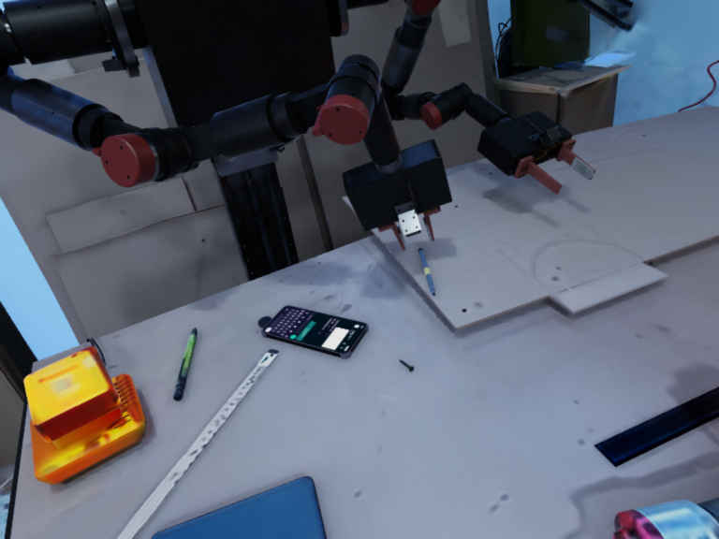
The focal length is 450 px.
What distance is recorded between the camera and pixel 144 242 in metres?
1.40

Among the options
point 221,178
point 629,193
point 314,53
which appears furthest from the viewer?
point 221,178

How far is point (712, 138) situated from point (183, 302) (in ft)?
5.06

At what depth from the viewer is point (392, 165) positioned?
2.024 ft

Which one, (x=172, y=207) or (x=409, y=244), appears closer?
(x=409, y=244)

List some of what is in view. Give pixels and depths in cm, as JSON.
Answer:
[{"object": "orange-yellow battery pack", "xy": [62, 399], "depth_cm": 52.4}, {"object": "white ruler", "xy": [185, 464], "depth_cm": 54.4}, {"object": "long black flat strip", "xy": [692, 413], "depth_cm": 51.9}, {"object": "orange-yellow battery charger", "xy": [52, 462], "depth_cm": 51.9}, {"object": "black smartphone", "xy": [308, 334], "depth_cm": 70.6}]

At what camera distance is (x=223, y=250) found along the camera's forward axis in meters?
1.51

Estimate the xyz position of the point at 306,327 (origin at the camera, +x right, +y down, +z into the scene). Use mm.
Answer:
(-84, 93, 719)

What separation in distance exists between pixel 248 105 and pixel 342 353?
0.36 meters

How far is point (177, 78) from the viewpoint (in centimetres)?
70.3

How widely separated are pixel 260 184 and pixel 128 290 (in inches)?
24.17

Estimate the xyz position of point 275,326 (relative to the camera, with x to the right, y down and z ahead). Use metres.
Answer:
(-0.135, 0.091, 0.733)

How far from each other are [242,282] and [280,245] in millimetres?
387

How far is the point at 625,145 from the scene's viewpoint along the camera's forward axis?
1103 millimetres

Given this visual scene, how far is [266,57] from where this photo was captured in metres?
0.75

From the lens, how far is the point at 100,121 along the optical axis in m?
0.60

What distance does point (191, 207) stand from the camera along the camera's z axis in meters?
1.45

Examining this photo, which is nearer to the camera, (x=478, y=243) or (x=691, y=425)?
(x=691, y=425)
